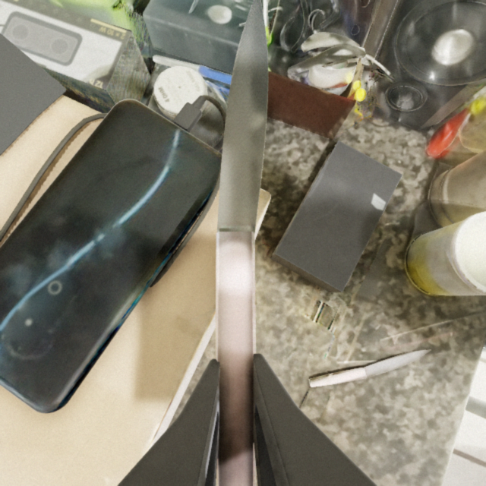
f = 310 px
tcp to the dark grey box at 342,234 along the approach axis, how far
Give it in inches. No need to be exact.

12 in

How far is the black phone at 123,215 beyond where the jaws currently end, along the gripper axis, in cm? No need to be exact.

7 cm

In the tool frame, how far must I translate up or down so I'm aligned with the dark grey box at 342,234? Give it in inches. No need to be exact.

3 in down

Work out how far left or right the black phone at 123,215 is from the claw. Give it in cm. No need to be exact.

5 cm to the left

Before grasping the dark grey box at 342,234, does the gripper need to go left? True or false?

false

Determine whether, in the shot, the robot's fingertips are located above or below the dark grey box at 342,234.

below

